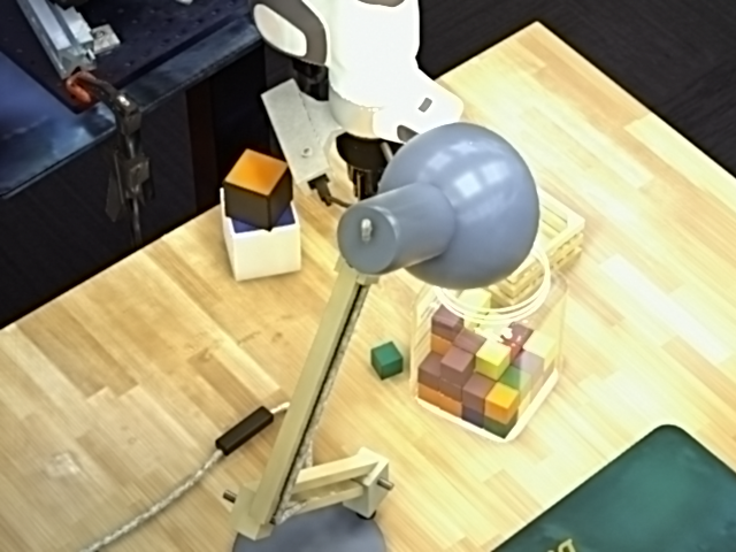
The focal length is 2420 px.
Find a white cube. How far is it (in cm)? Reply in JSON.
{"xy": [253, 262], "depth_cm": 253.5}
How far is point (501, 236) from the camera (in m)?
2.01
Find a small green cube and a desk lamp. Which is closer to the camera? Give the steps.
Small green cube: pixel (385, 366), depth ≈ 245.1 cm
Desk lamp: pixel (462, 215), depth ≈ 199.6 cm
Depths: 199.6 < 245.1
Closer: desk lamp
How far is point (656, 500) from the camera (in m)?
2.29
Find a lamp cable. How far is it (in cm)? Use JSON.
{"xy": [234, 442], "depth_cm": 239.4}
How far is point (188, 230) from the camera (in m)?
2.60
